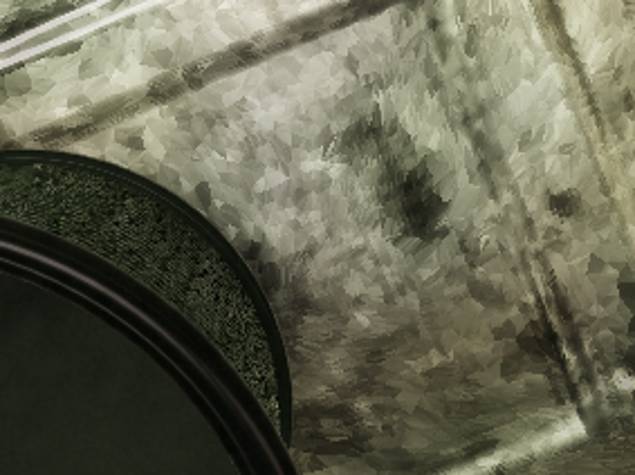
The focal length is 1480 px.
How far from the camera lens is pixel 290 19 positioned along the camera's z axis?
0.762ft

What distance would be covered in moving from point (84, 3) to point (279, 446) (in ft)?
0.358

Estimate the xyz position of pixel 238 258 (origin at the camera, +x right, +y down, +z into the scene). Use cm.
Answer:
(-1.2, 0.3, 23.3)

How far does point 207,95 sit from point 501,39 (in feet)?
0.155

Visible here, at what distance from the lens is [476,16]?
0.233 meters

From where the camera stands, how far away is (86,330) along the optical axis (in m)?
0.235

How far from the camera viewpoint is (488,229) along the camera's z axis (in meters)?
0.238

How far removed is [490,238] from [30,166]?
74mm

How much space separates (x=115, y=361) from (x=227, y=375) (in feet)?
0.313

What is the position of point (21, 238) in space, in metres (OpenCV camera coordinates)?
(-0.028, 0.000, 0.141)

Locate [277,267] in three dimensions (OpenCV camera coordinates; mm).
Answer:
(-7, 5, 239)

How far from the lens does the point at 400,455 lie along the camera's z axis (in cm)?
24.4

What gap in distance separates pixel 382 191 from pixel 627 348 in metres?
0.047

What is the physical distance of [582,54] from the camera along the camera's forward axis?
0.235 m

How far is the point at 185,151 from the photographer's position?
23.5 centimetres

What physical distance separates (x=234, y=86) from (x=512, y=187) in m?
0.047

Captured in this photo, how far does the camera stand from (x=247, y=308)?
224mm

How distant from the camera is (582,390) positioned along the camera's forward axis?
243 millimetres
